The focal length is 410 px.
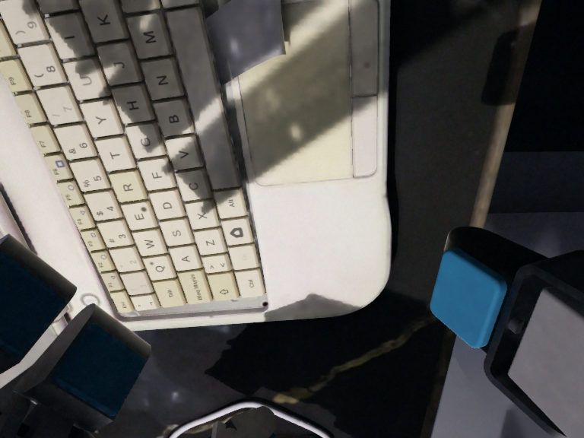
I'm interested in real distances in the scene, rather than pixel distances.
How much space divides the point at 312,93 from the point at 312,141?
22mm

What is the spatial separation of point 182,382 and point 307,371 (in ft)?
0.325

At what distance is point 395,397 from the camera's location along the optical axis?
32.0cm

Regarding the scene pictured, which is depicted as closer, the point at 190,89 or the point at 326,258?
the point at 190,89

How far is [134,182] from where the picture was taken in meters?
0.202

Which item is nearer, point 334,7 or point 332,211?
point 334,7

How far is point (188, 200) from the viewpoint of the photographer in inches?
8.19

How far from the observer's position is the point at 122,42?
16.9cm

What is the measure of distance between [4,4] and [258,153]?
0.379 ft

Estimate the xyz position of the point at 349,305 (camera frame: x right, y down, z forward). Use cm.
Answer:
(3.4, 5.2, 24.6)

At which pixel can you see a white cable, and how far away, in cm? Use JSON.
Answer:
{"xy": [292, 417], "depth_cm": 33.0}

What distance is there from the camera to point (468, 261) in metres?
0.103

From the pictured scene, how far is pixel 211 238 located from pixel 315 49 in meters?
0.108

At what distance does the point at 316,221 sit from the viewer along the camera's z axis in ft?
0.711

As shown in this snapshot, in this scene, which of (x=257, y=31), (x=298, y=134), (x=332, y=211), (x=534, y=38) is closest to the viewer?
(x=257, y=31)

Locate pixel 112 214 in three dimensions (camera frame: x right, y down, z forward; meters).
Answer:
(-0.092, -0.002, 0.211)

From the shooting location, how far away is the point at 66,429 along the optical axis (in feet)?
0.385

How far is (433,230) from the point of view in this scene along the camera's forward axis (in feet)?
0.792
